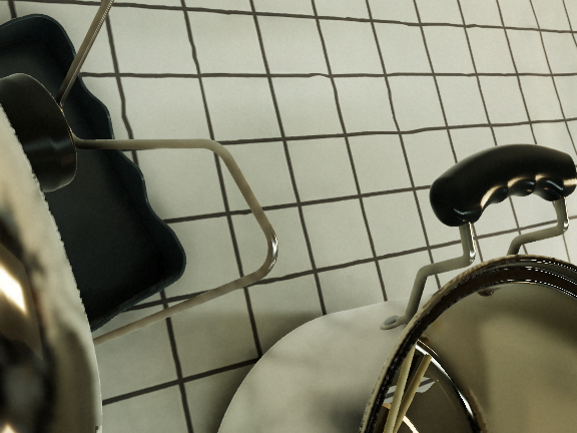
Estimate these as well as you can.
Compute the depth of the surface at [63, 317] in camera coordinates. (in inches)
4.5
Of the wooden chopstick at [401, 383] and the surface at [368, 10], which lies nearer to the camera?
wooden chopstick at [401, 383]
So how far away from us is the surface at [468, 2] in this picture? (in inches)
20.5
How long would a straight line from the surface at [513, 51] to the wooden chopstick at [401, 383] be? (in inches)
11.7
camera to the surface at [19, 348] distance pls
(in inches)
4.0
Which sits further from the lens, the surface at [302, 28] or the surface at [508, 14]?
surface at [508, 14]
